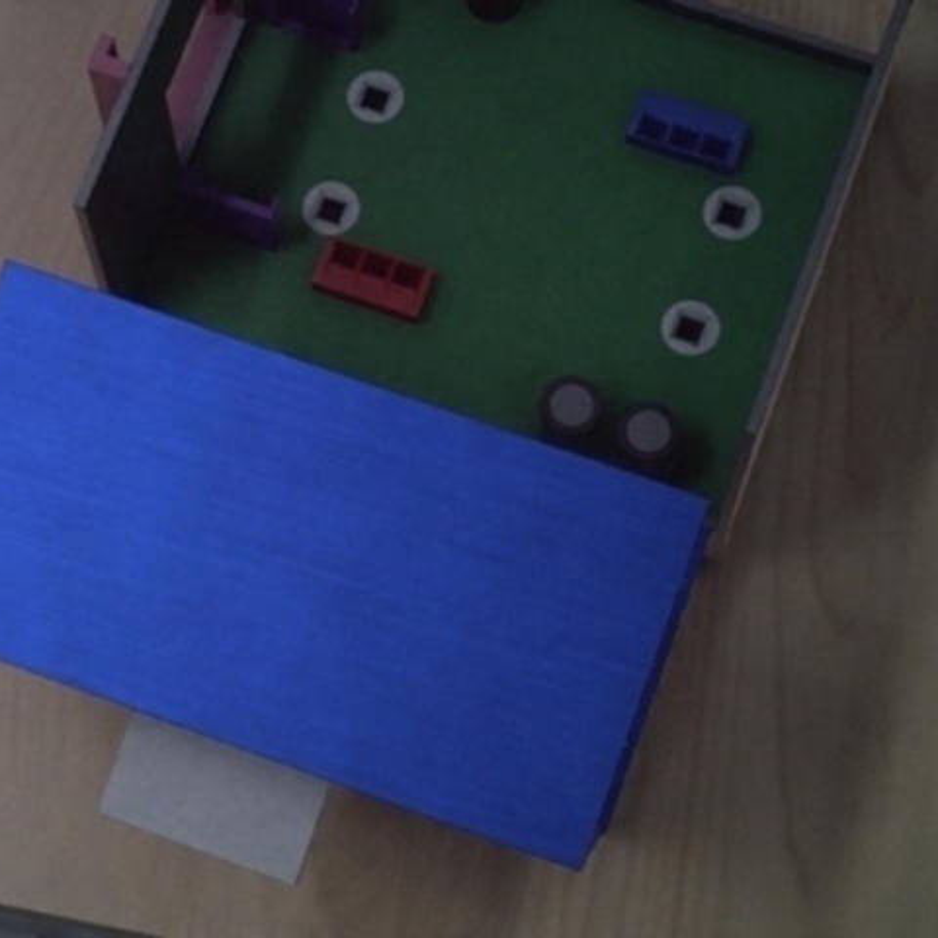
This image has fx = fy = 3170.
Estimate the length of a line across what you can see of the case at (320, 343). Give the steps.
Real size ≈ 16.6 cm
Endpoints: (90, 262), (742, 492)
Size in pixels = sqrt((742 - 90)^2 + (492 - 262)^2) = 691 px
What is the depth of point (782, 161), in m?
0.788
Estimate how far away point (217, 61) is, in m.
0.799
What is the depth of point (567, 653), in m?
0.629
